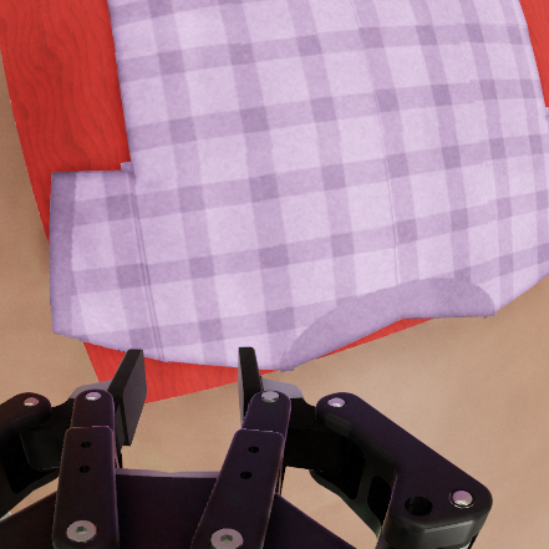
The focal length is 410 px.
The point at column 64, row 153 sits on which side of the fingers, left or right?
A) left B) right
A)
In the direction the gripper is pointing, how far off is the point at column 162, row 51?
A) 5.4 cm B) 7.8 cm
B)
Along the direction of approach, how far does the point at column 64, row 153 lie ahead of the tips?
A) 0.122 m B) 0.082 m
B)
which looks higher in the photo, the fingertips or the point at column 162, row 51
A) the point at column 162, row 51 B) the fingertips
A)
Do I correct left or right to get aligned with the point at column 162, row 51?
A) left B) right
A)
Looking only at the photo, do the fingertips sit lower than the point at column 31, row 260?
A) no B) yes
B)
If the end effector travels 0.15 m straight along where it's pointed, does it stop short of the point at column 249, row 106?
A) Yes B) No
B)
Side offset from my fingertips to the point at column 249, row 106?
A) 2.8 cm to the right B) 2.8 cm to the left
A)
